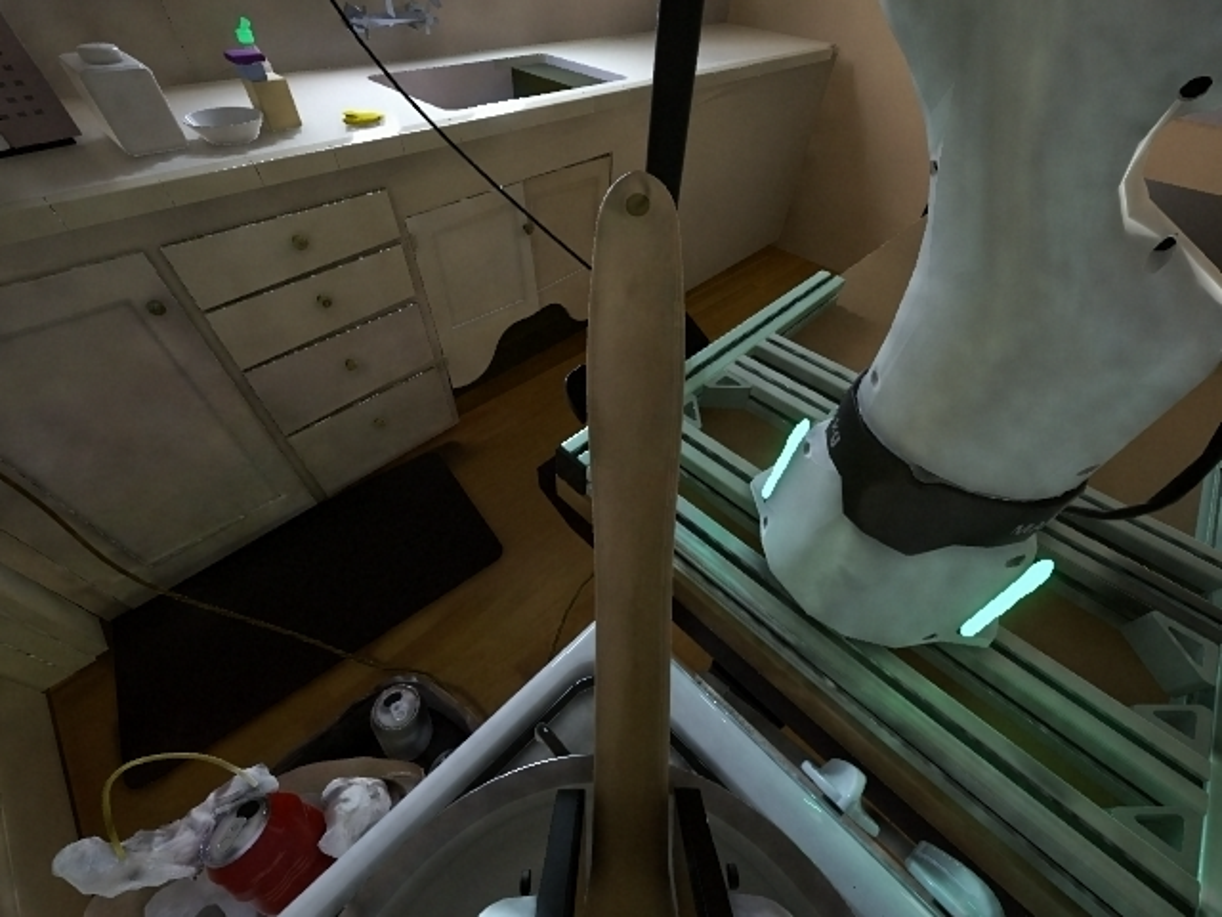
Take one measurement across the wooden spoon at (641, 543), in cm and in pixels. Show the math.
Physical size ≈ 2.0 cm
Edge pixels: (593, 543), (673, 543)
Size in the image = 673 − 593 = 80 px
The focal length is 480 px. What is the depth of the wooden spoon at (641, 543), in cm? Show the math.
Distance from the camera = focal length × physical size / size in the image = 480 × 2.0 / 80 = 12.0 cm
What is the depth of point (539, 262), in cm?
161.5
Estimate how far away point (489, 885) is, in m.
0.188
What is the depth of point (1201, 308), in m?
0.164
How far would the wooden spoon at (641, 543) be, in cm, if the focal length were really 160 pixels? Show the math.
Distance from the camera = focal length × physical size / size in the image = 160 × 2.0 / 80 = 4.0 cm
